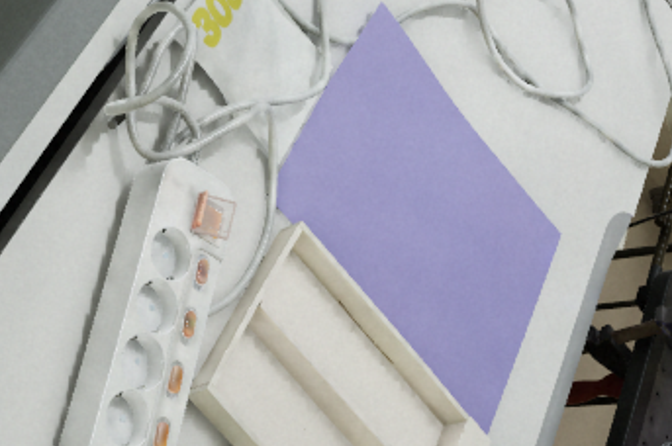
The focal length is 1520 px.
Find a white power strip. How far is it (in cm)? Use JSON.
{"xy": [155, 366], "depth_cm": 107.9}
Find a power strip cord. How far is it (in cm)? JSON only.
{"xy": [194, 130], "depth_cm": 118.0}
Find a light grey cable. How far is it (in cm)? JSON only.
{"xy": [488, 28], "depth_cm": 154.7}
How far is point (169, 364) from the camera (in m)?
1.077
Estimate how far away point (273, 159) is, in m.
1.258
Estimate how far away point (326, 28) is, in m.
1.350
